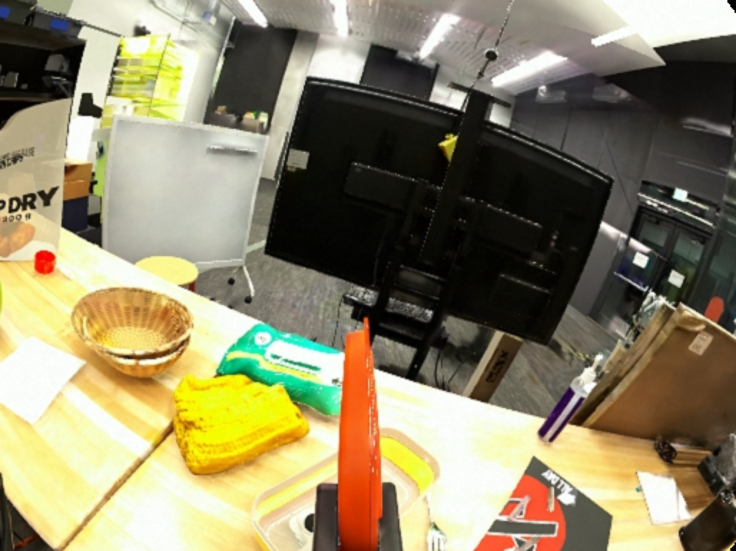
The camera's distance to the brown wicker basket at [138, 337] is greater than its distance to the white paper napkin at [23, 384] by 189 millimetres.
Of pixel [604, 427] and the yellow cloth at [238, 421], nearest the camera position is the yellow cloth at [238, 421].
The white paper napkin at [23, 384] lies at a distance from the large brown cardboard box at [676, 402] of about 1355 millimetres.
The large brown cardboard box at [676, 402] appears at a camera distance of 506 millimetres.
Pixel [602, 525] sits 319 millimetres from the camera.
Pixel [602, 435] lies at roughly 575 millimetres from the camera.
